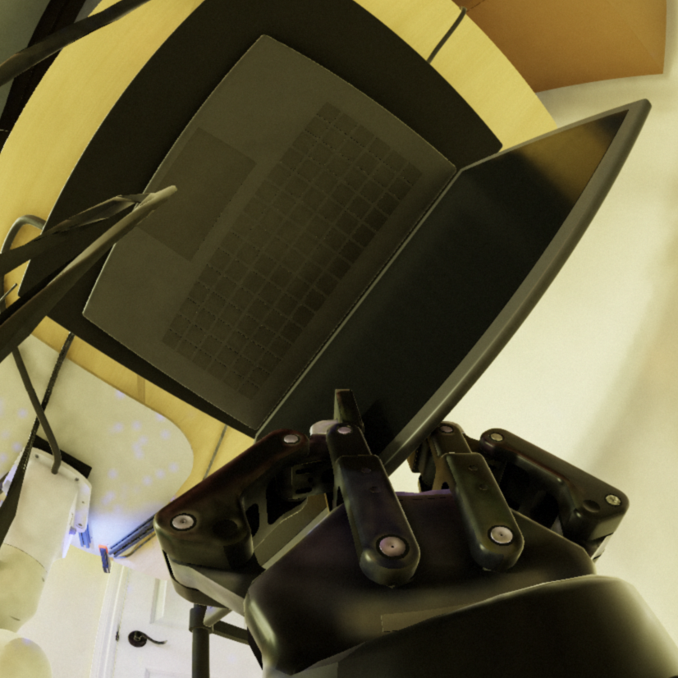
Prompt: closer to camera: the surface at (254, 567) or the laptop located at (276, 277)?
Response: The surface at (254, 567) is closer.

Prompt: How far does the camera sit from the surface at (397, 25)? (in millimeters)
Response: Depth: 352 mm.

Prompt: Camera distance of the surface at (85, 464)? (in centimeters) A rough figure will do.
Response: Maybe 48 cm.

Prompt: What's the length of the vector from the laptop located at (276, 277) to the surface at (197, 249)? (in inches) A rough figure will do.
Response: Roughly 3 in.

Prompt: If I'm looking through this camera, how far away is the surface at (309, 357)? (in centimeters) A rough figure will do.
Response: Maybe 35 cm.

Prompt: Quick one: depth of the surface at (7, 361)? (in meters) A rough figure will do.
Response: I'd estimate 0.38 m.

